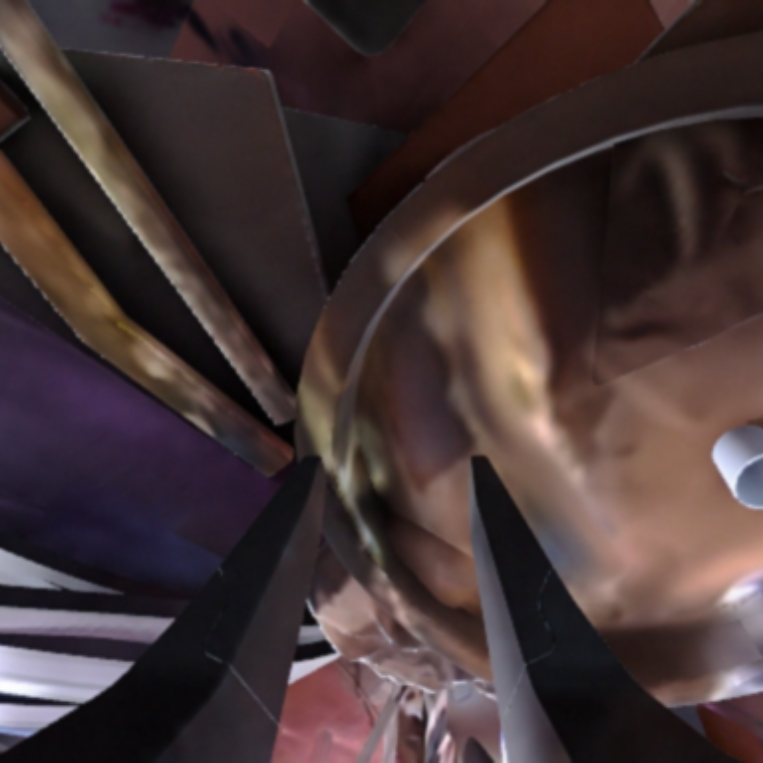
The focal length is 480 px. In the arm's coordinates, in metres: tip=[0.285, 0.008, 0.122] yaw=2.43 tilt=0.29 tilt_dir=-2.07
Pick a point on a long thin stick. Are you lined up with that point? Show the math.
Long thin stick: at (94, 140)
Going straight down, the gripper lands at: (411, 392)
Offset right in the image: about -0.108 m
Offset up in the image: about 0.075 m
Image right, in the arm's axes = (cos(yaw), sin(yaw)) = (cos(2.43), sin(2.43)) = (-0.757, 0.653)
Image up, in the arm's axes = (-sin(yaw), cos(yaw)) = (-0.653, -0.757)
Move = offset right * image right + offset up * image up = -0.108 * (-0.757, 0.653) + 0.075 * (-0.653, -0.757) = (0.033, -0.127) m
Goal = tip + move = (0.285, 0.008) + (0.033, -0.127) = (0.318, -0.119) m
Distance to move = sqrt(0.033^2 + (-0.127)^2) = 0.131 m
Lined up (within 0.02 m)? 0.131 >= 0.02, so no
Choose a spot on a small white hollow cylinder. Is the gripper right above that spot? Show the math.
Small white hollow cylinder: at (748, 471)
Going straight down, the gripper lands at: (411, 392)
Offset right in the image: about 0.114 m
Offset up in the image: about -0.025 m
Image right, in the arm's axes = (cos(yaw), sin(yaw)) = (cos(2.43), sin(2.43)) = (-0.757, 0.653)
Image up, in the arm's axes = (-sin(yaw), cos(yaw)) = (-0.653, -0.757)
Move = offset right * image right + offset up * image up = 0.114 * (-0.757, 0.653) + (-0.025) * (-0.653, -0.757) = (-0.070, 0.093) m
Goal = tip + move = (0.285, 0.008) + (-0.070, 0.093) = (0.215, 0.101) m
Distance to move = sqrt((-0.070)^2 + 0.093^2) = 0.116 m
Lined up (within 0.02 m)? 0.116 >= 0.02, so no
